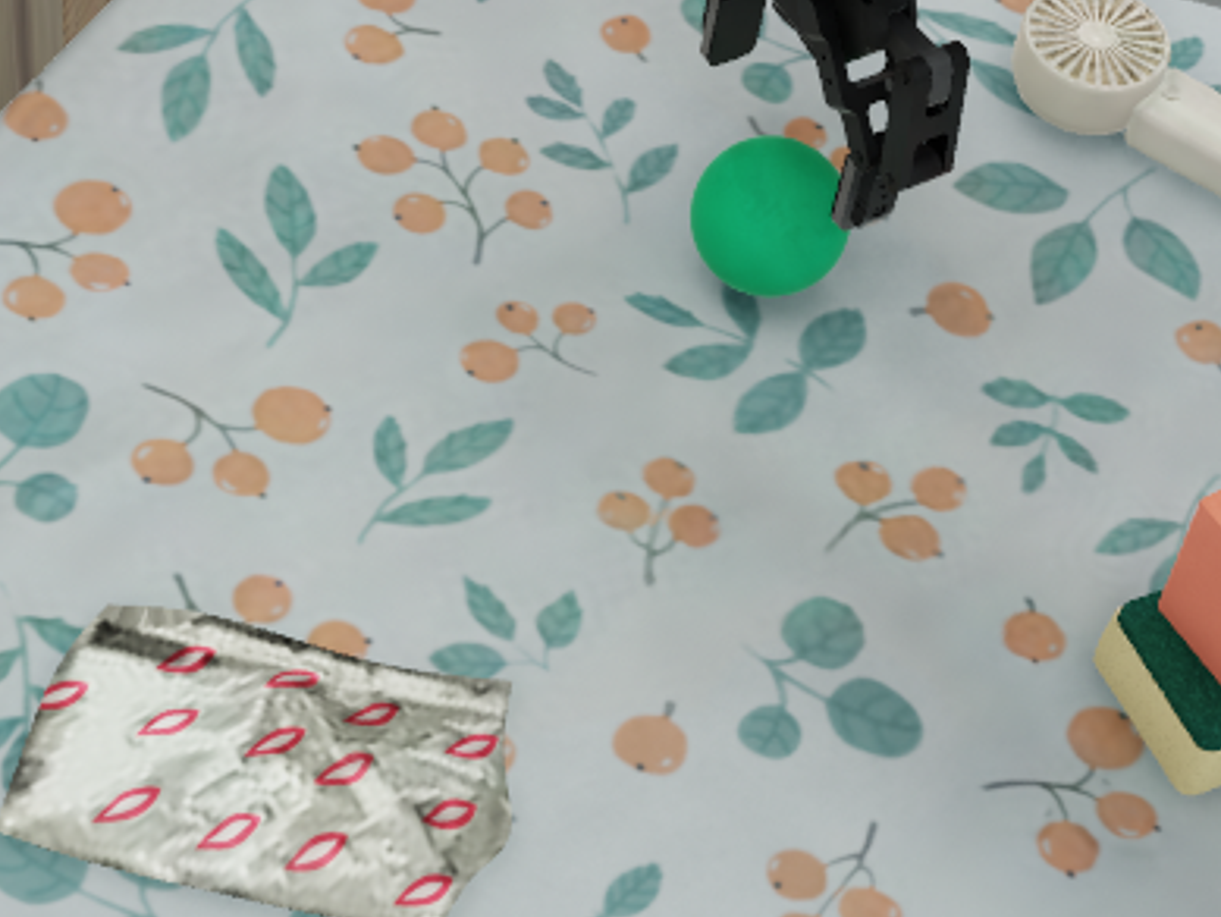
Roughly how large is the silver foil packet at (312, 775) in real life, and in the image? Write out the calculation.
Physical size ≈ 16.6 cm
Endpoints: (34, 714), (511, 819)
Apparent size = √((511 − 34)² + (819 − 714)²) = 488 px
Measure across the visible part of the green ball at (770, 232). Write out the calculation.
Physical size ≈ 6.1 cm
Endpoints: (754, 138), (781, 295)
Apparent size = √((781 − 754)² + (295 − 138)²) = 159 px
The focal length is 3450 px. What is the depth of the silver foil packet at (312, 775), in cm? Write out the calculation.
Distance = focal length × physical size / apparent size = 3450 × 16.6 / 488 = 117.4 cm
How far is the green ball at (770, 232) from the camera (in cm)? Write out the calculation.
Distance = focal length × physical size / apparent size = 3450 × 6.1 / 159 = 132.4 cm
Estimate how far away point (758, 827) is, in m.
1.20
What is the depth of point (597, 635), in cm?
124.0
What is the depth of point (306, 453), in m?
1.27
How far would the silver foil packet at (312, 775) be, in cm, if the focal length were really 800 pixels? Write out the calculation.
Distance = focal length × physical size / apparent size = 800 × 16.6 / 488 = 27.2 cm
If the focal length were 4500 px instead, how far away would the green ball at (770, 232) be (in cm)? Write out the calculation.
Distance = focal length × physical size / apparent size = 4500 × 6.1 / 159 = 172.6 cm
